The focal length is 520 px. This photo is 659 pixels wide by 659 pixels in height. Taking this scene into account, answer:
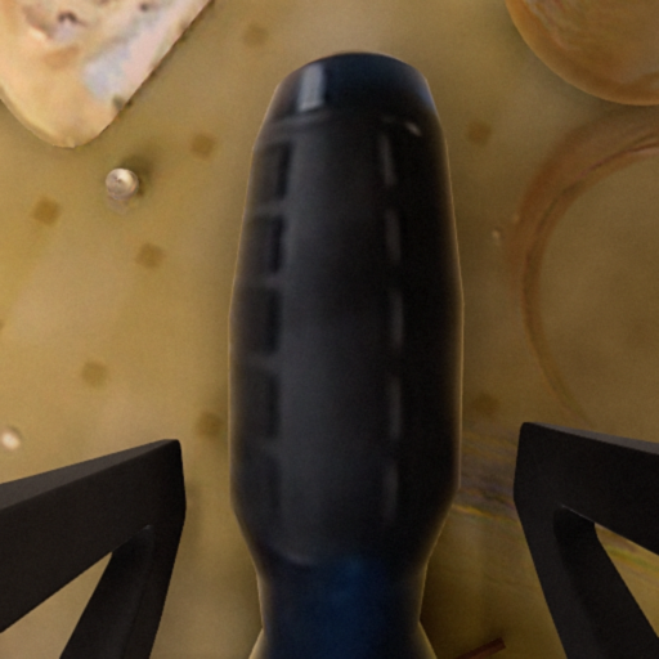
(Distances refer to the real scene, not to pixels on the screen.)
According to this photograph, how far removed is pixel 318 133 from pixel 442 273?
0.026m

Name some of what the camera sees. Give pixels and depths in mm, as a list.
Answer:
- reddish-brown strip (479,653): 97 mm
- small bead (117,188): 101 mm
- blue black screwdriver (372,370): 66 mm

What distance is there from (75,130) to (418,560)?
10.0cm

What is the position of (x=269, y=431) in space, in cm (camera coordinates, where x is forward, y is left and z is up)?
(7.0, 0.8, -1.4)

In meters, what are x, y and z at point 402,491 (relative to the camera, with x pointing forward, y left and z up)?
(0.069, -0.010, -0.021)

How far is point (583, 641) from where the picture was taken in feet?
0.208

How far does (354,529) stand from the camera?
0.068m

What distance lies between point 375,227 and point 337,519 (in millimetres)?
39

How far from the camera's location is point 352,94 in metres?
0.072

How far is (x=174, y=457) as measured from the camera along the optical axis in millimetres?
80

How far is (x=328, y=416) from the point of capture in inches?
2.63

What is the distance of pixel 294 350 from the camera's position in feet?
0.222

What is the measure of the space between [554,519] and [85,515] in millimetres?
59

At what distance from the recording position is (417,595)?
79 mm

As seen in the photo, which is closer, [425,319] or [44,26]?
[425,319]

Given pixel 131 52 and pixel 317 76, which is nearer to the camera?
pixel 317 76

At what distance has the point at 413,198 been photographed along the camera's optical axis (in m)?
0.070
